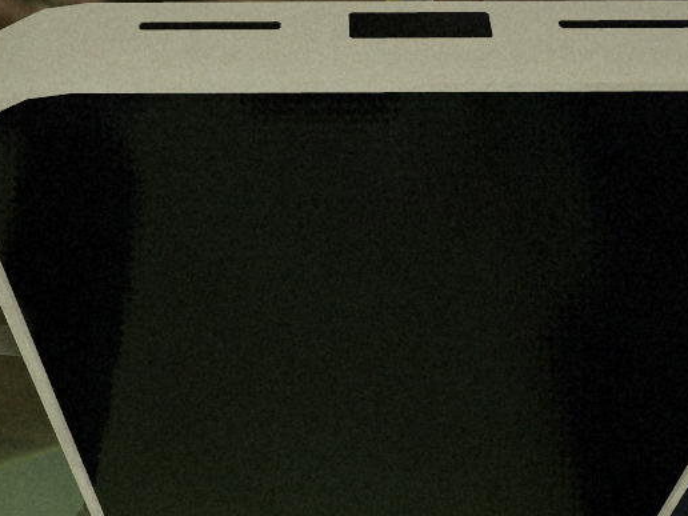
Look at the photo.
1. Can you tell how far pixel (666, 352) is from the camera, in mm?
103
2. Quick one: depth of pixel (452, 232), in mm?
88
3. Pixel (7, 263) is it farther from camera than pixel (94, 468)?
nope
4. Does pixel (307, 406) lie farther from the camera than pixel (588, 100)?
yep
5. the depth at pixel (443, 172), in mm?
82
